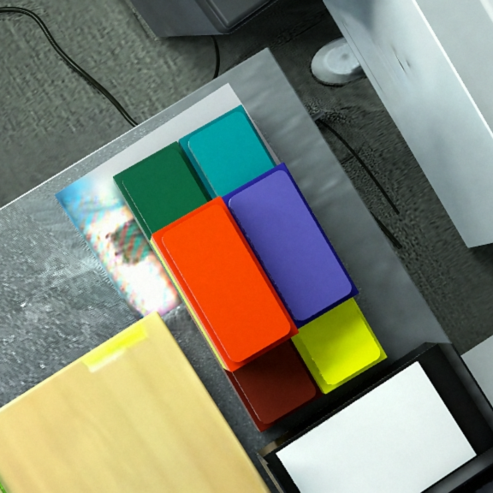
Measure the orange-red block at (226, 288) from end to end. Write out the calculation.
Actual size: about 18.9 cm
Endpoints: (184, 215), (264, 353)
Apparent size = sqrt((264 - 184)^2 + (353 - 215)^2) = 160 px
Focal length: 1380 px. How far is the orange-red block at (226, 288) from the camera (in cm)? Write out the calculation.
Depth = focal length * actual size / apparent size = 1380 * 18.9 / 160 = 163.0 cm
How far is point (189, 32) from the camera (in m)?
2.387
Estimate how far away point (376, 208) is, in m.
2.747
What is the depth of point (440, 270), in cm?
275.4
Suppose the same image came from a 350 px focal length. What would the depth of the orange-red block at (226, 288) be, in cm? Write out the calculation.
Depth = focal length * actual size / apparent size = 350 * 18.9 / 160 = 41.3 cm
